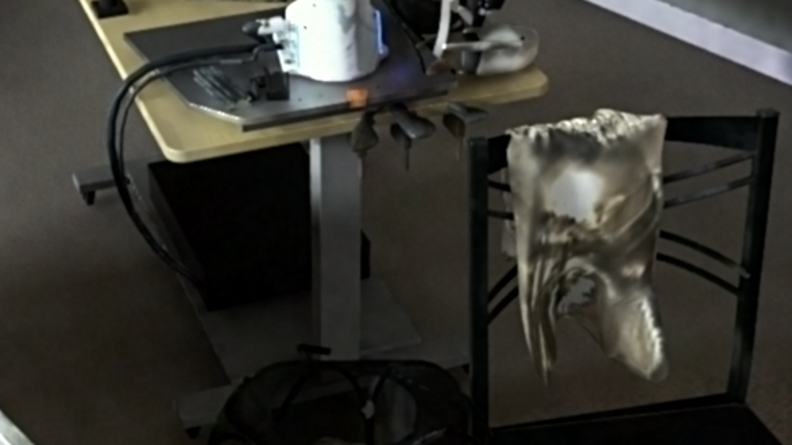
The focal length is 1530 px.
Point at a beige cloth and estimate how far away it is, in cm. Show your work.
Pixel: (603, 274)
Edge pixels: (501, 247), (657, 247)
Size in the image = 657 − 501 = 156 px
Actual size ≈ 22.8 cm
Distance = focal length × actual size ÷ size in the image = 1530 × 22.8 ÷ 156 = 223.6 cm
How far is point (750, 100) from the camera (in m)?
4.07
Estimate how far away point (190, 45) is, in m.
2.68
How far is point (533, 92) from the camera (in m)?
2.61
